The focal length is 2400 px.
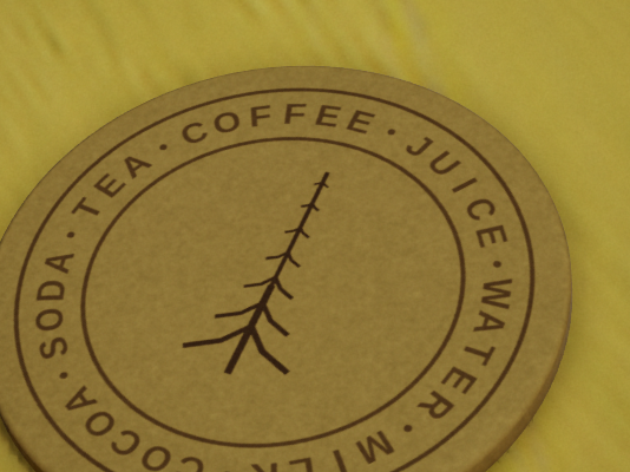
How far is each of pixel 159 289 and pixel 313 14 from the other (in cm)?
6.9

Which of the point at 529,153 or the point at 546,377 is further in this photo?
the point at 529,153

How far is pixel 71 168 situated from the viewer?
0.413m

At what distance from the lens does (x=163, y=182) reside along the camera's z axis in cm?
40.8

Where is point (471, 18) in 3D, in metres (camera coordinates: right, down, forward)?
(0.028, -0.039, 0.431)

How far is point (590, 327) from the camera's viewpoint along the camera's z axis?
0.386 meters

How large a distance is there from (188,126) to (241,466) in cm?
7.1

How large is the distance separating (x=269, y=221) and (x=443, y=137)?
0.109ft

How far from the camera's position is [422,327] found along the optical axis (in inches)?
15.07

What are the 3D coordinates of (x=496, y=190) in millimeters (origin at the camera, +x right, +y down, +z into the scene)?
(30, -8, 398)

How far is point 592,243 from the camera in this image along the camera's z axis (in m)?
0.396

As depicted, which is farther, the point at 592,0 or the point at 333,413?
the point at 592,0

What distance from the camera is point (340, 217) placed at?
39.9 centimetres

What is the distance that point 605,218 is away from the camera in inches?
15.70

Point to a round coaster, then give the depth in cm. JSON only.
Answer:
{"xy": [343, 315], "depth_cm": 38.6}

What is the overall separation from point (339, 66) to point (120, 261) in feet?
0.189

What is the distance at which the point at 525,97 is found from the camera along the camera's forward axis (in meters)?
0.417
